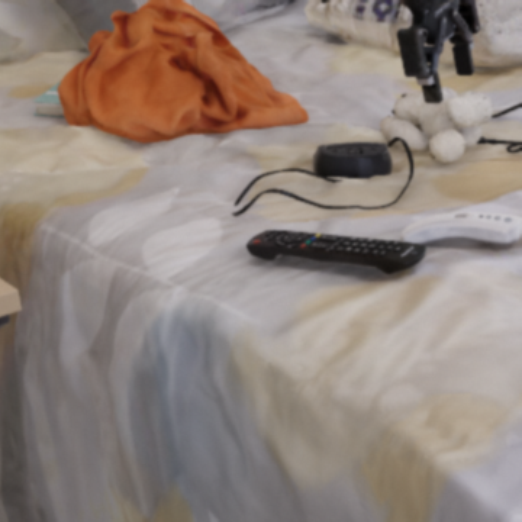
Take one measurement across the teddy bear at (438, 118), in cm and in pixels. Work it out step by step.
Physical size: about 12.4 cm
Opposite edges: (396, 101), (481, 135)
Size in pixels = sqrt((481 - 396)^2 + (135 - 101)^2) = 92 px
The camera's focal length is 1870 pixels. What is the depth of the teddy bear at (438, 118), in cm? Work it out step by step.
Distance from the camera = focal length * physical size / size in pixels = 1870 * 12.4 / 92 = 252.0 cm
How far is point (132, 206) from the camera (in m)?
2.401
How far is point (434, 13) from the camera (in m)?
2.195
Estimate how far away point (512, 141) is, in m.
2.430
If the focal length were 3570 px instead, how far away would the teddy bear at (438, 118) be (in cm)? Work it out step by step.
Distance from the camera = focal length * physical size / size in pixels = 3570 * 12.4 / 92 = 481.2 cm
